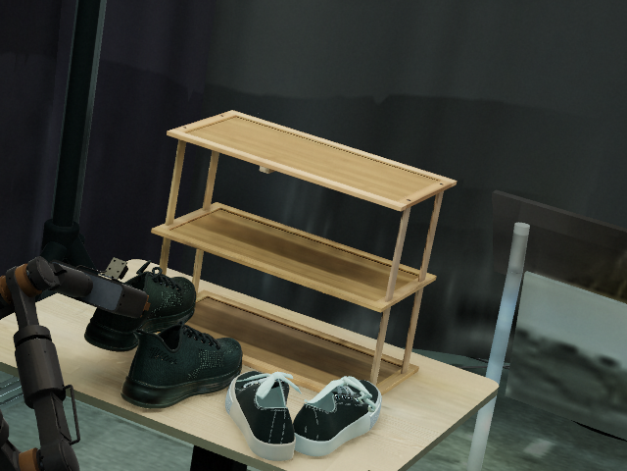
depth to the surface at (282, 50) (meters): 4.90
the surface at (290, 349) depth estimate (meters): 3.36
measured depth of the black mesh sneaker at (161, 382) (meters): 3.04
sensor-to-surface at (215, 377) distance (meters): 3.14
camera proximity the surface at (180, 34) vs the surface at (401, 352): surface at (401, 352)
true distance the surface at (180, 34) to the black mesh sneaker at (161, 382) (meters): 1.97
the surface at (282, 50) distance from the surface at (215, 377) (meters): 1.90
lens-to-surface at (617, 274) distance (meters): 4.61
